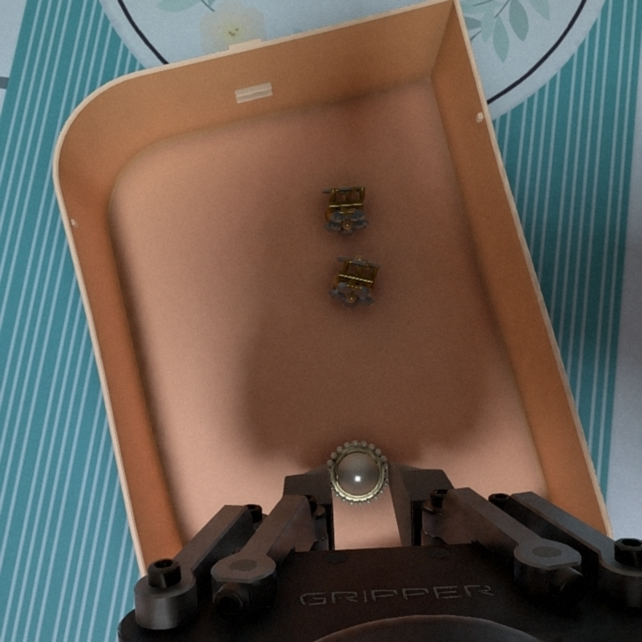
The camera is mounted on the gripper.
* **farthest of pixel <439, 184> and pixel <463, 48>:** Pixel <439, 184>.
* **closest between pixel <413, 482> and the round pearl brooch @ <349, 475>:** Pixel <413, 482>.
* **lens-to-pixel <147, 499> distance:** 214 mm.
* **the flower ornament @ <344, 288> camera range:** 238 mm.
